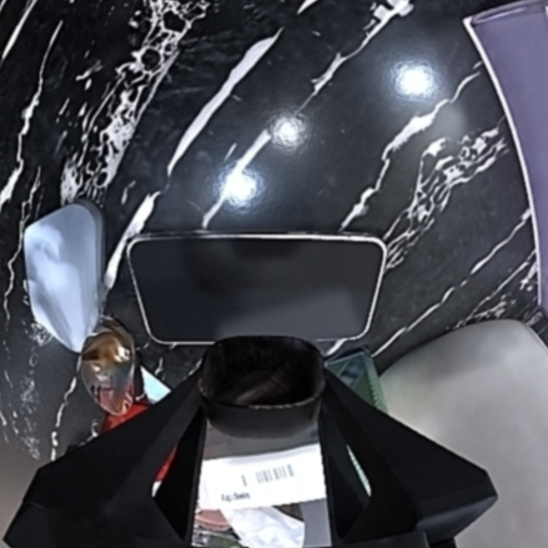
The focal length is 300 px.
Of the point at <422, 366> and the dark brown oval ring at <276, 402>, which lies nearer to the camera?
The dark brown oval ring at <276, 402> is in front.
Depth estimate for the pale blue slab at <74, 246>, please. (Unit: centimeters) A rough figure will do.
14 centimeters, roughly.
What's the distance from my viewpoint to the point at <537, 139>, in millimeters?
It's 107 millimeters away.
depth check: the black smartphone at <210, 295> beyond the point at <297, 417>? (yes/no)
yes
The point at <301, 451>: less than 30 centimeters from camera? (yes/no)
yes
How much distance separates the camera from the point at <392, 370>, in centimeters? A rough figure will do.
Close to 20 centimeters.
